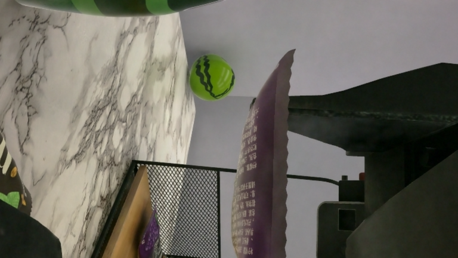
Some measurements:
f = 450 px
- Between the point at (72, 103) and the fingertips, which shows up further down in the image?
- The fingertips are further down in the image.
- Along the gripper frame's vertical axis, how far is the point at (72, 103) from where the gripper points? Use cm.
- The gripper's vertical error to the point at (72, 103), expressed in its own frame, is 3.4 centimeters down.
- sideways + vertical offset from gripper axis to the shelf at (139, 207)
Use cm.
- It's 9.0 centimeters to the left and 17.2 centimeters down.
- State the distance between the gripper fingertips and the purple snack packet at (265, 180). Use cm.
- Something like 3.0 centimeters.
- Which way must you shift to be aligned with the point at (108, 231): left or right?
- Going by the photo, left.
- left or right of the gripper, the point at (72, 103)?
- Going by the photo, left.
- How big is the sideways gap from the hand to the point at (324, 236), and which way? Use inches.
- Looks like 2.6 inches to the right.
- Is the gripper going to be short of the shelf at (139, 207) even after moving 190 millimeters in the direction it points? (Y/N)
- Y
